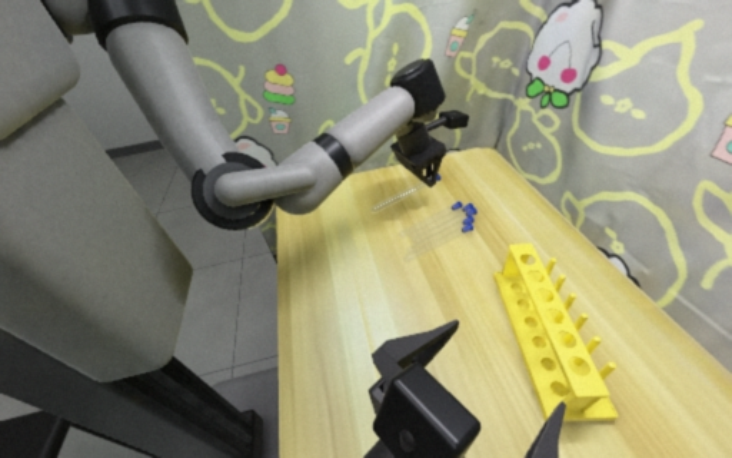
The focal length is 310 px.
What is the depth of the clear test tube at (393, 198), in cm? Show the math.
True size ≈ 12.9 cm
Opposite edges: (370, 211), (425, 183)
Apparent size = sqrt((425 - 370)^2 + (211 - 183)^2) = 62 px
Distance = focal length * true size / apparent size = 310 * 12.9 / 62 = 64.5 cm
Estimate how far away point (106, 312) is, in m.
0.303
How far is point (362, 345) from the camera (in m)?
0.493
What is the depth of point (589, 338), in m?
0.464
